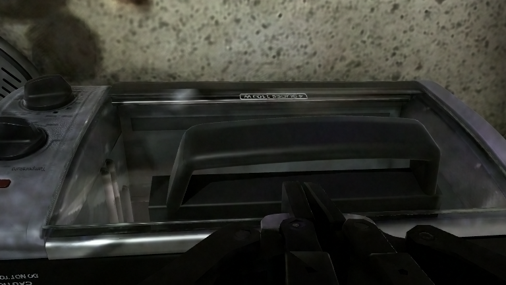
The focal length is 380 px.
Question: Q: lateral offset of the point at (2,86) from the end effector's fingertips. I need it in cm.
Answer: 25.9 centimeters left

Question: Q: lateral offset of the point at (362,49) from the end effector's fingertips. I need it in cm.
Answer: 9.8 centimeters right

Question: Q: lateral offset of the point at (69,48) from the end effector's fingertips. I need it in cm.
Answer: 19.0 centimeters left

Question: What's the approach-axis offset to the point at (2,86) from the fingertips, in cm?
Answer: 22.3 centimeters

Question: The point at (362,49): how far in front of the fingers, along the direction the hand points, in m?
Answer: 0.242 meters

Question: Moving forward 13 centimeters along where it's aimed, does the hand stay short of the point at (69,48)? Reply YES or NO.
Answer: YES

